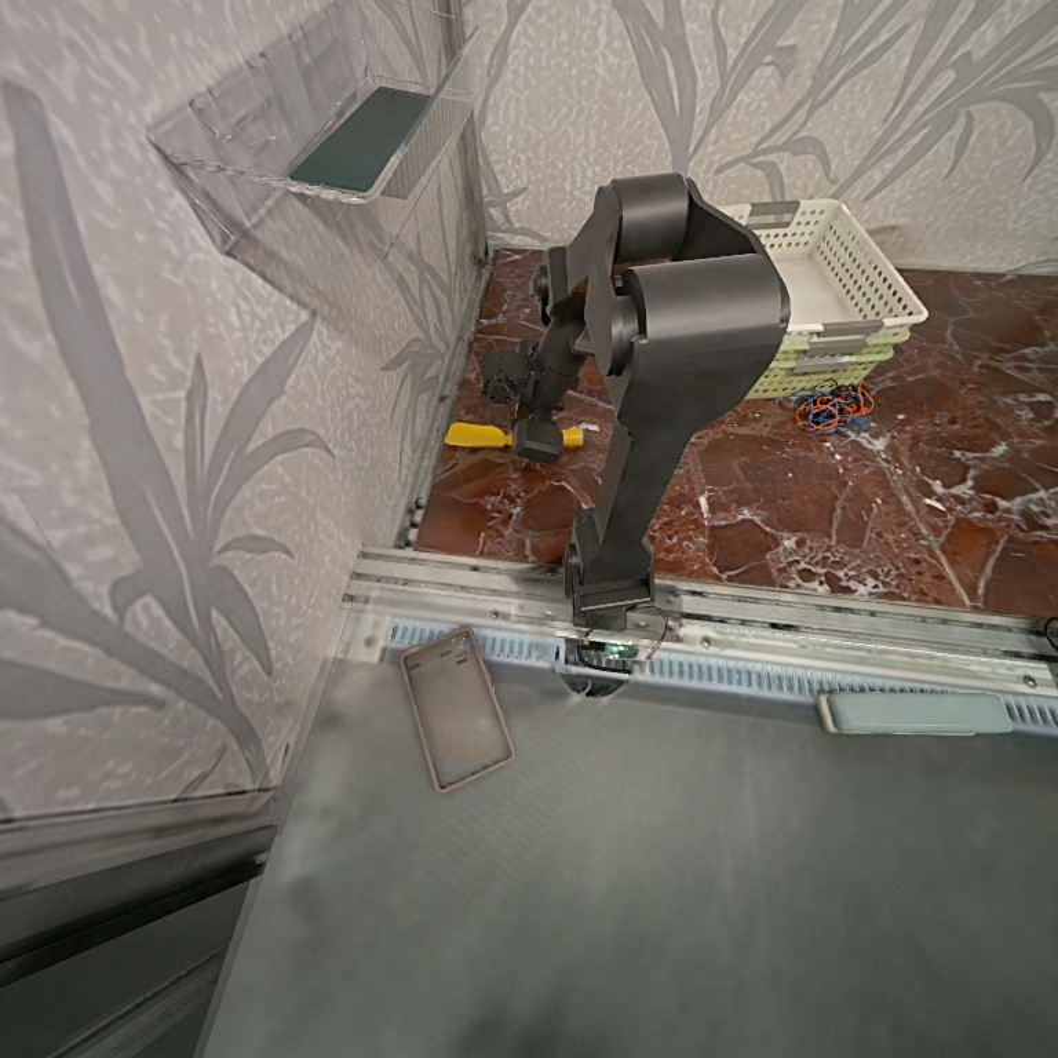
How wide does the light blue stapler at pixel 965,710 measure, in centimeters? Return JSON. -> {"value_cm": 3.9}
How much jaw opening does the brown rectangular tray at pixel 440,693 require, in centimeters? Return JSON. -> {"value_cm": 9.1}
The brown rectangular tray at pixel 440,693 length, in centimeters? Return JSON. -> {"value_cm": 15.1}
